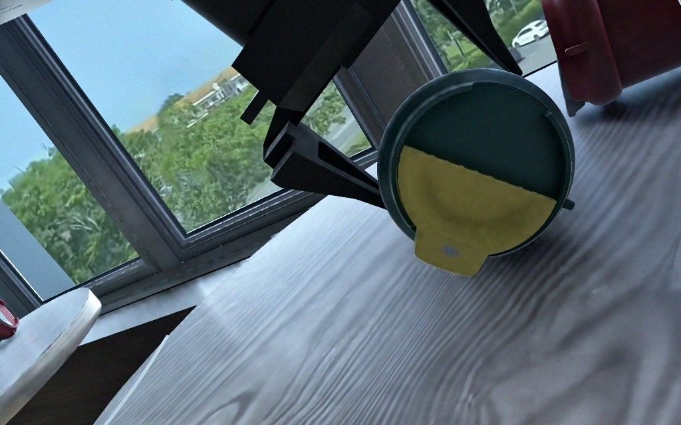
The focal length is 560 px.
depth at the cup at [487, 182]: 239 mm
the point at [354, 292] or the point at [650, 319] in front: The point at [650, 319]
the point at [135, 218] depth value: 997 mm
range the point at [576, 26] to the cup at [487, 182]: 126 mm
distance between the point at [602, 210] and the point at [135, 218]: 887 mm
